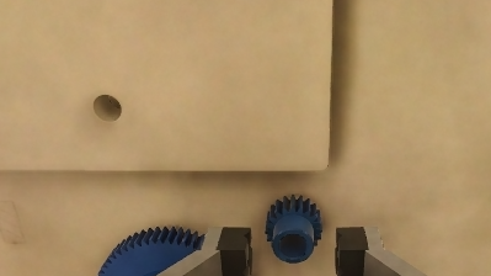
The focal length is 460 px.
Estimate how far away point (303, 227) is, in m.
0.17
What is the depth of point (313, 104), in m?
0.15
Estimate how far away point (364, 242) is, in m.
0.15
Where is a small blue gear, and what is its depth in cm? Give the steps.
Pixel: (303, 233)
Endpoints: (293, 194), (293, 263)
Span in the image = 263 - 194 = 69 px
True span ≈ 2.7 cm
Depth = focal length · true span / span in the image = 460 · 2.7 / 69 = 18.0 cm
